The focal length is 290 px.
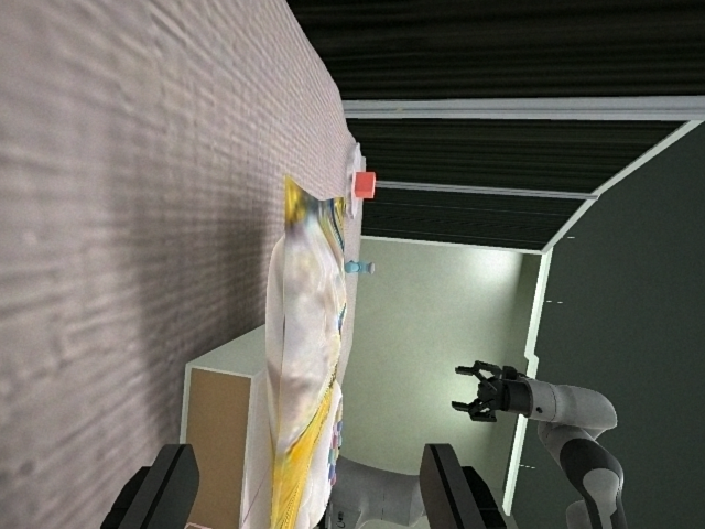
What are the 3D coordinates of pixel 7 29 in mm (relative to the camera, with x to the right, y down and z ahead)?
(-91, -62, 68)

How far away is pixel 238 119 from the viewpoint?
0.610ft

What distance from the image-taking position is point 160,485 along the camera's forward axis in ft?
0.236

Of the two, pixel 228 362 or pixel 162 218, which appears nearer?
pixel 162 218

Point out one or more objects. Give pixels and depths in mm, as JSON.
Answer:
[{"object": "white flower-shaped plate", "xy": [353, 160], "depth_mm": 655}, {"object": "yellow white snack bag", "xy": [316, 223], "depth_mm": 152}]

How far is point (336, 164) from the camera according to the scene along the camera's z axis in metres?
0.539

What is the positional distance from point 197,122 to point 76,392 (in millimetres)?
131

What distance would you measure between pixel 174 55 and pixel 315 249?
109 millimetres

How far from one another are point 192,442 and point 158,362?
0.180ft

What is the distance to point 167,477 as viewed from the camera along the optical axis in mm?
74

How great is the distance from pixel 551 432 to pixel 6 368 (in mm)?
944

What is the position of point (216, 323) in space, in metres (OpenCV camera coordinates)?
(-0.089, 0.037, 0.181)

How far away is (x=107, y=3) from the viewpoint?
9.4 centimetres

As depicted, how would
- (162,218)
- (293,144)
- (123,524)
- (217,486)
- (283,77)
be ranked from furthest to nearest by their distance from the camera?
1. (293,144)
2. (283,77)
3. (217,486)
4. (162,218)
5. (123,524)

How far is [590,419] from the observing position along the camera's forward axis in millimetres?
710

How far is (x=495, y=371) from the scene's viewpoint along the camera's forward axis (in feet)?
2.470

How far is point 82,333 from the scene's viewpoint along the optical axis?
95 mm

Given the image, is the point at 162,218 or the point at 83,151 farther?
the point at 162,218
